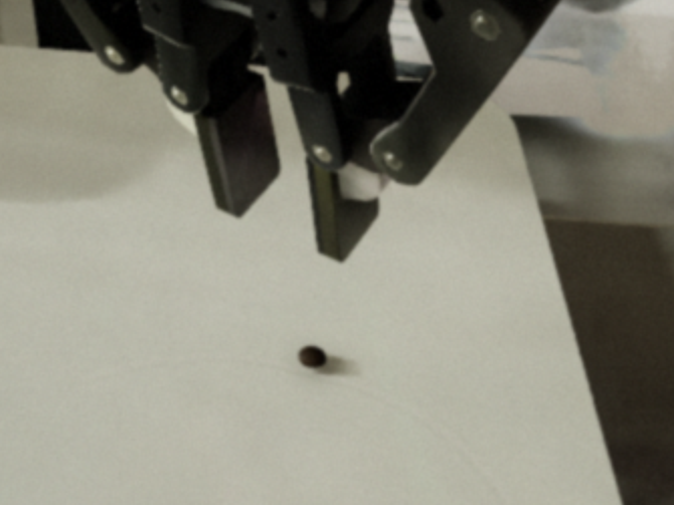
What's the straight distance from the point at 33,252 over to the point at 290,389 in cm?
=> approx. 10.9 cm
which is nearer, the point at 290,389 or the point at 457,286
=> the point at 290,389
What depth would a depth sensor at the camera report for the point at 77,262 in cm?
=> approx. 33.2 cm
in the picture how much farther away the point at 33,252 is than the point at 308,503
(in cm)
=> approx. 7.7 cm
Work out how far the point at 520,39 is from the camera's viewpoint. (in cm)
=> approx. 16.2 cm
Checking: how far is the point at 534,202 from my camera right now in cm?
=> approx. 38.3 cm
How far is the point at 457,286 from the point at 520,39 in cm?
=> approx. 18.2 cm
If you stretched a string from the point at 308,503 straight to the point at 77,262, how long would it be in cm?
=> approx. 12.8 cm
